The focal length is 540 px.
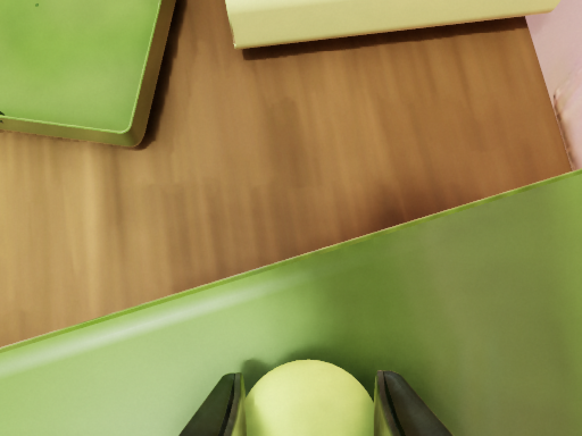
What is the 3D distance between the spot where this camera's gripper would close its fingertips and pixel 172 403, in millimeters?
27

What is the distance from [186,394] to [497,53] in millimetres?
329

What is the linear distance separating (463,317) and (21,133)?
0.325 m

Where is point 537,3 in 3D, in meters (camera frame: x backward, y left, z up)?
(-0.321, -0.145, 0.126)

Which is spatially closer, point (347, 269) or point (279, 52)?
point (347, 269)

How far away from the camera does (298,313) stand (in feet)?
0.358

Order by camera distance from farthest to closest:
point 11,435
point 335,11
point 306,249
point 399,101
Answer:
point 399,101, point 306,249, point 335,11, point 11,435

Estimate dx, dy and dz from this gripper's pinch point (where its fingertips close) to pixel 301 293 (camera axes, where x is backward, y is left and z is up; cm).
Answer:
(-1.5, 0.1, 1.7)

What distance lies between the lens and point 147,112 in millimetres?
337

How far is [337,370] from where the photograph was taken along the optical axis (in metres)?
0.090

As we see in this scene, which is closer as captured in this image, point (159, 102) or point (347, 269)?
point (347, 269)

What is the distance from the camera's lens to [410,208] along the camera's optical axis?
332mm

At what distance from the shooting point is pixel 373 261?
0.112 m

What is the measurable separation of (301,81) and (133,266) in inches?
6.23

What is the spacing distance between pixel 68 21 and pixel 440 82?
25.0 centimetres

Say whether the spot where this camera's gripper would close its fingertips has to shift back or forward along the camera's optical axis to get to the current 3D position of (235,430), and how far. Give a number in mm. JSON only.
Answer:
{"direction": "back", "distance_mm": 19}

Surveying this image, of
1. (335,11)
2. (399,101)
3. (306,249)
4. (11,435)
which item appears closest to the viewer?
(11,435)

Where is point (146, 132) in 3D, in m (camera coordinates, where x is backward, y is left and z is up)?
(-0.347, 0.092, 0.055)

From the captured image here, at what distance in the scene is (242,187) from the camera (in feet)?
1.105

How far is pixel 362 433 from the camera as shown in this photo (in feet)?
0.273

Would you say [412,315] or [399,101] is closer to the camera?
[412,315]

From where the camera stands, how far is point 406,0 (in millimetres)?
302

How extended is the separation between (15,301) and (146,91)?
0.481ft

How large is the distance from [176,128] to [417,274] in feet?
0.869

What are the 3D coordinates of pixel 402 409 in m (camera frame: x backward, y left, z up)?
(-0.080, -0.016, -0.028)

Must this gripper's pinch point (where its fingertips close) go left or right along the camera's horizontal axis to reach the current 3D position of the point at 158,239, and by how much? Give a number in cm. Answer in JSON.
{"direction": "left", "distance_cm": 8.3}

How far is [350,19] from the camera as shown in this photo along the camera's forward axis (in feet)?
1.027
